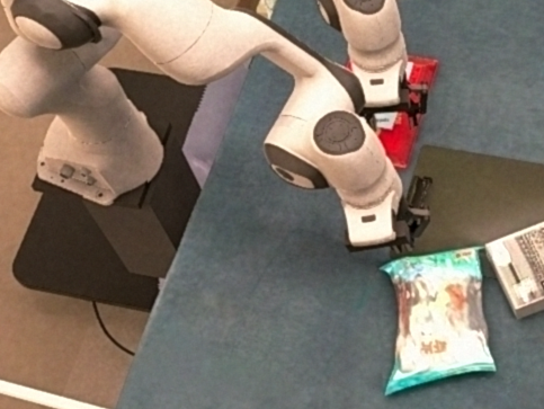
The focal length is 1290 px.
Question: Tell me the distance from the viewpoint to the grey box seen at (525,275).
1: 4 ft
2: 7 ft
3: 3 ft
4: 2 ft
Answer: 2

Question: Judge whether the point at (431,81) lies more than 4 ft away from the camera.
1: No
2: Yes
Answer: 2

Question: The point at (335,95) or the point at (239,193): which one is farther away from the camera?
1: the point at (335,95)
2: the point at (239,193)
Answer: 2

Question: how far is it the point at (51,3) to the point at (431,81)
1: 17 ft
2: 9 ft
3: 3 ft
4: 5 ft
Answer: 3

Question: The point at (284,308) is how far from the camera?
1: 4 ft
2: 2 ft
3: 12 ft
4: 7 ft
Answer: 4

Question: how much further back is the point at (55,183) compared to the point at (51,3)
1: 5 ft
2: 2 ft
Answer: 2

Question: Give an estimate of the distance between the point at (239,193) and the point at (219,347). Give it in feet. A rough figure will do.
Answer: 1 ft

